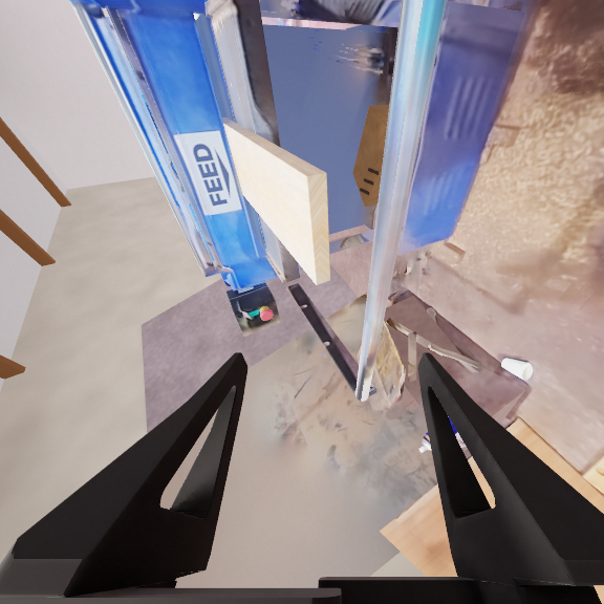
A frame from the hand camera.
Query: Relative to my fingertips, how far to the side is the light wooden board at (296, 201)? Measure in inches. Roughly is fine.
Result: My estimate is 2 in left.
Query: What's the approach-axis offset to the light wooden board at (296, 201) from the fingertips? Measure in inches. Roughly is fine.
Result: It's 10 in.
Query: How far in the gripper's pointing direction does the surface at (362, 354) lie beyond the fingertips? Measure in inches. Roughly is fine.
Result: 5 in forward.
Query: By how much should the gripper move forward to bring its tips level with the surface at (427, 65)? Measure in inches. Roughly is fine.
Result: Approx. 5 in.
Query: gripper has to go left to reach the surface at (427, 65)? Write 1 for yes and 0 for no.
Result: 0
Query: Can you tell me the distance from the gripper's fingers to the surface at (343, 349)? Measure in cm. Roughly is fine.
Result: I'd put it at 43 cm.
